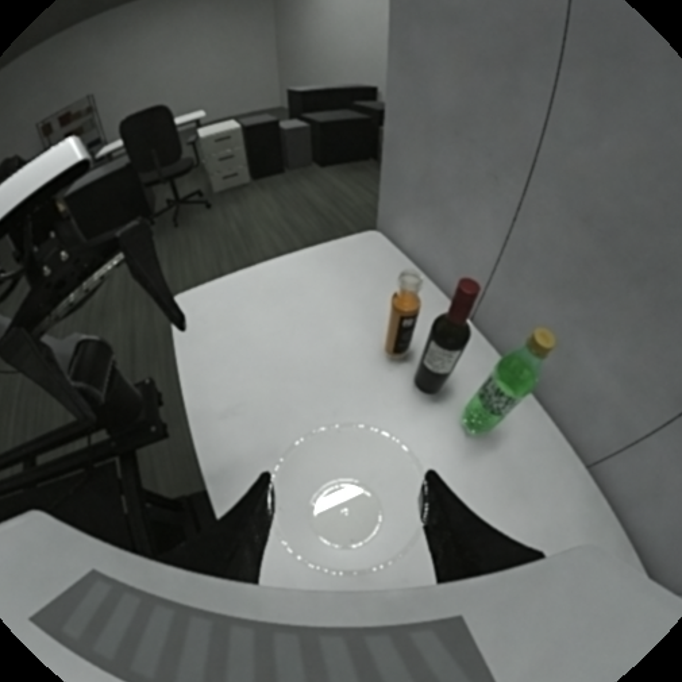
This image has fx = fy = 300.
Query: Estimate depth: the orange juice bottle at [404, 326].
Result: Roughly 48.9cm
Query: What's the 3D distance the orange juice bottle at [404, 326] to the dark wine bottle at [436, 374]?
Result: Roughly 9.5cm
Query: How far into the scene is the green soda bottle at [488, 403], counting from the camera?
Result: Roughly 38.4cm
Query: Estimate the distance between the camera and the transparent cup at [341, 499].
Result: Roughly 20.0cm
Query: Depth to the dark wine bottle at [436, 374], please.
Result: Roughly 46.3cm
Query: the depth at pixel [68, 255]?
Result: Roughly 13.2cm
